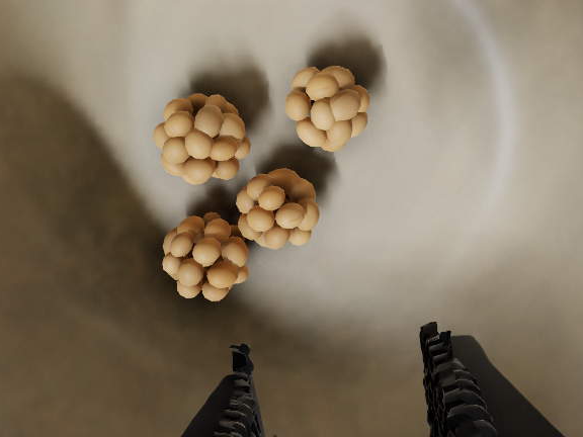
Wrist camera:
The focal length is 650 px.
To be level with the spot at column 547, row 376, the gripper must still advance 4.6 centimetres.
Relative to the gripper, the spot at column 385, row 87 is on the right.
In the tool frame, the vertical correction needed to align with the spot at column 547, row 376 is 4.2 centimetres down.
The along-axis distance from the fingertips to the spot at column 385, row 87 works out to 9.6 centimetres.
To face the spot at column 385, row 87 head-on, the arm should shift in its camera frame up.
